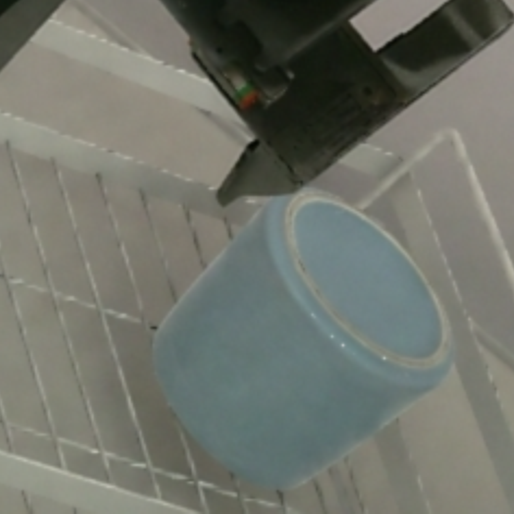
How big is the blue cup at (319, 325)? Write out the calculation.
Physical size: about 12.4 cm
Opposite edges: (200, 445), (401, 244)
Apparent size = sqrt((401 - 200)^2 + (445 - 244)^2) = 284 px
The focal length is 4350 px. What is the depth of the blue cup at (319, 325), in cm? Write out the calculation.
Depth = focal length * physical size / apparent size = 4350 * 12.4 / 284 = 189.9 cm
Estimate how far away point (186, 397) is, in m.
1.797
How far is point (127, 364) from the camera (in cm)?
190.2
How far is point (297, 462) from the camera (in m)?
1.800
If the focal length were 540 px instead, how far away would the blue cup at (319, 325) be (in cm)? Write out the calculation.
Depth = focal length * physical size / apparent size = 540 * 12.4 / 284 = 23.6 cm
